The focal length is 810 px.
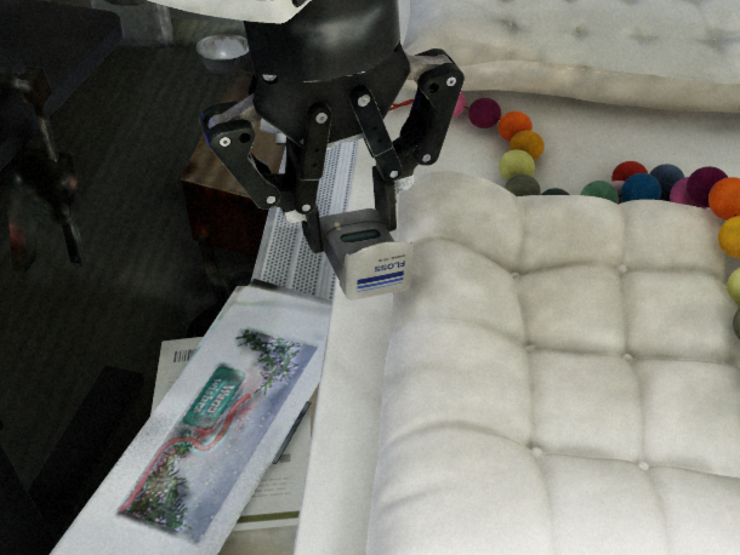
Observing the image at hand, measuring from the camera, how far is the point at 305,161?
418 mm

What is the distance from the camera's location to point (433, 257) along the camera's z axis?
48.7 centimetres

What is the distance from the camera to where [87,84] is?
2050mm

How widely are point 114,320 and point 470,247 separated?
114.1 cm

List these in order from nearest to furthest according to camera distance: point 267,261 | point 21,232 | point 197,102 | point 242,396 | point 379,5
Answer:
1. point 379,5
2. point 242,396
3. point 21,232
4. point 267,261
5. point 197,102

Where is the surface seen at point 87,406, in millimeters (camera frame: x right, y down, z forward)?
(-441, 202, 1261)

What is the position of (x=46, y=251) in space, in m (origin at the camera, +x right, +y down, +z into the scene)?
(-0.653, -0.053, 1.627)

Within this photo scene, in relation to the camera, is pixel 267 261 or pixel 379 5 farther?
pixel 267 261

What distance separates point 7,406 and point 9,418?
0.03 m

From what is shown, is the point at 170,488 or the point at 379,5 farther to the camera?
the point at 170,488

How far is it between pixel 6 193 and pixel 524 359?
0.52m

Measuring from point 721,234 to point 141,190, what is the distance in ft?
4.81

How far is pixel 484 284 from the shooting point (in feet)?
1.54

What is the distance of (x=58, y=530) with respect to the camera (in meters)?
1.13

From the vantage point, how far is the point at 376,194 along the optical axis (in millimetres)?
482

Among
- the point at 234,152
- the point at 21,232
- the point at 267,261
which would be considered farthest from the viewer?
the point at 267,261

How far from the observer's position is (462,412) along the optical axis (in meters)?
0.41

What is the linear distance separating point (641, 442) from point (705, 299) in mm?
102

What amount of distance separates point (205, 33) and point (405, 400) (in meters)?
2.02

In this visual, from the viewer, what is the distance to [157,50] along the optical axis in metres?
2.17

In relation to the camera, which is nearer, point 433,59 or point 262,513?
point 433,59

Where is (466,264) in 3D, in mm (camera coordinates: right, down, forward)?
(57, -8, 478)

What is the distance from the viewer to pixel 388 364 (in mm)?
456
